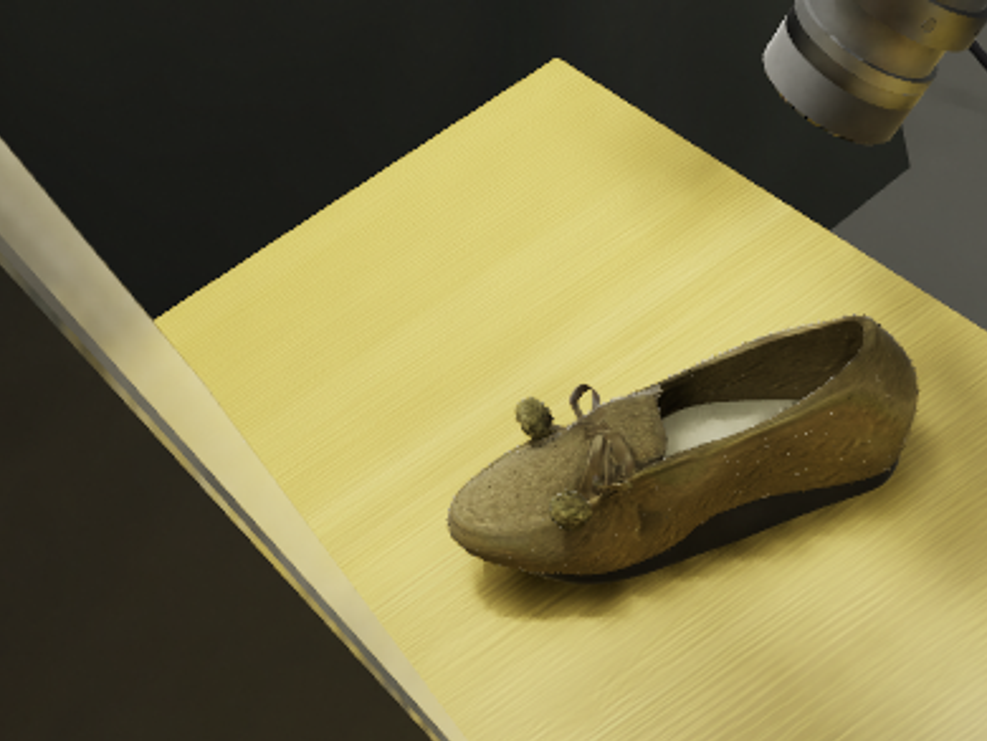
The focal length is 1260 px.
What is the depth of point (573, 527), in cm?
59.4
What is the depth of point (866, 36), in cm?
41.9
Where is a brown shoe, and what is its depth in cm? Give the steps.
Location: (854, 393)
Edges: (445, 525), (918, 395)
Size in the image = √((918 - 445)² + (525 - 395)²) = 491 px
Actual size ≈ 23.9 cm
Distance from the camera = focal length · actual size / size in the image = 1260 · 23.9 / 491 = 61.3 cm
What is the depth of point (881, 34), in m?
0.417
